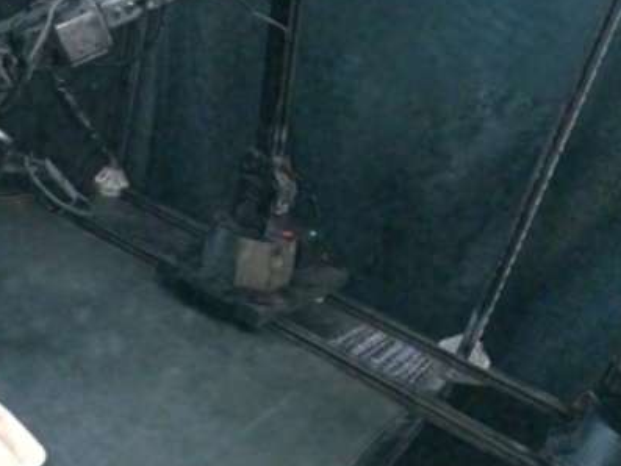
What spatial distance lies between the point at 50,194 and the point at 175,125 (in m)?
0.533

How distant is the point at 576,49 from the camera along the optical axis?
772 millimetres

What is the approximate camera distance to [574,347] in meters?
0.838

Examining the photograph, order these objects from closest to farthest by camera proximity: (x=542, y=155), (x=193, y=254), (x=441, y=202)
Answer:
(x=542, y=155), (x=193, y=254), (x=441, y=202)

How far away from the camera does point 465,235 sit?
887 mm

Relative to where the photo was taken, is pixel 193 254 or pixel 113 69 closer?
pixel 193 254

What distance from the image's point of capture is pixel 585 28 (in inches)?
30.10

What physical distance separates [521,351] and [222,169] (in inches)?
23.46

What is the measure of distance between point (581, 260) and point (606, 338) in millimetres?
121

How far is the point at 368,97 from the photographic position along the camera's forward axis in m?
0.981

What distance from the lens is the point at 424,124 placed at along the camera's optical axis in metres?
0.928

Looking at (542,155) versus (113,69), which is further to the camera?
(113,69)

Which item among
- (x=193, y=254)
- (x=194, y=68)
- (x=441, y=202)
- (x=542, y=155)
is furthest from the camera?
(x=194, y=68)

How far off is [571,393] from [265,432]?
0.500 m

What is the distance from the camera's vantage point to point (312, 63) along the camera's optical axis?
994mm

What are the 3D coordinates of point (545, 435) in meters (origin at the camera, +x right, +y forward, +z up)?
(0.347, 0.856, -0.302)

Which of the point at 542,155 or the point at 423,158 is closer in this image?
the point at 542,155

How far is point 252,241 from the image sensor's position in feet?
2.535

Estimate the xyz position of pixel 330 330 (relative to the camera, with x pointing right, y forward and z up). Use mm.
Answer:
(29, 842, -145)

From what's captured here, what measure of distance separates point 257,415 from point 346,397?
0.129 metres

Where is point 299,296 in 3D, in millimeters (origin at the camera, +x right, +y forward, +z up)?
(-17, 813, -91)

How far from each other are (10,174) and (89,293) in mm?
365

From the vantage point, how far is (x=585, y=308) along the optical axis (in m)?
0.832
